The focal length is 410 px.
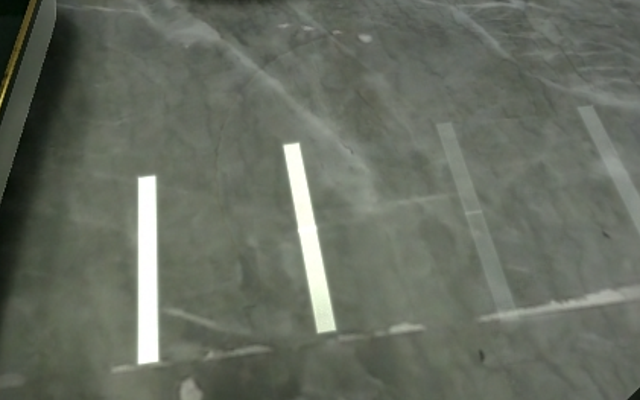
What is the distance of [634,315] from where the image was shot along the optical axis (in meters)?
0.113

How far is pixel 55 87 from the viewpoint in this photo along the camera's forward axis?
0.136 metres

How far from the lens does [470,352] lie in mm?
105

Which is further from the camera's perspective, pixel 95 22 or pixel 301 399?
pixel 95 22

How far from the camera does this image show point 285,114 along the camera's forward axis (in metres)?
0.136

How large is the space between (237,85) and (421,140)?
6.3cm

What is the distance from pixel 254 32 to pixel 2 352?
12.7 cm

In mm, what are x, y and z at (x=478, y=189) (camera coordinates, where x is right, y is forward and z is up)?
(46, 127, 2)

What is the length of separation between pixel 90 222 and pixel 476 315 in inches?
4.34

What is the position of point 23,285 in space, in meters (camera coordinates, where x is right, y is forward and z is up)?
(-0.081, 0.105, -0.023)

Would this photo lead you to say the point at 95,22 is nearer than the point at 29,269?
No

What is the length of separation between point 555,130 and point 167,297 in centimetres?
12.8

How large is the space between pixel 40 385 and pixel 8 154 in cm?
6.5

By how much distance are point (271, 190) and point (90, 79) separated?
0.076 metres

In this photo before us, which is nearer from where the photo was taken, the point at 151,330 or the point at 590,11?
the point at 151,330

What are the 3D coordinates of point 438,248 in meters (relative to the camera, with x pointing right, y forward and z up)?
(0.033, 0.118, -0.014)

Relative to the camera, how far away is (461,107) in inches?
5.56

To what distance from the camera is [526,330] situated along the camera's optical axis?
10.9 cm

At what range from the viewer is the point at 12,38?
0.457 feet

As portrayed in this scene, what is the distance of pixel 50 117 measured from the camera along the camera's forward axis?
0.130 m

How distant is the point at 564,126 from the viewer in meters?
0.140

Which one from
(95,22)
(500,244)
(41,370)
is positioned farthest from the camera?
(95,22)

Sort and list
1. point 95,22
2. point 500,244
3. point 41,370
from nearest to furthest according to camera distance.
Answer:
point 41,370 < point 500,244 < point 95,22
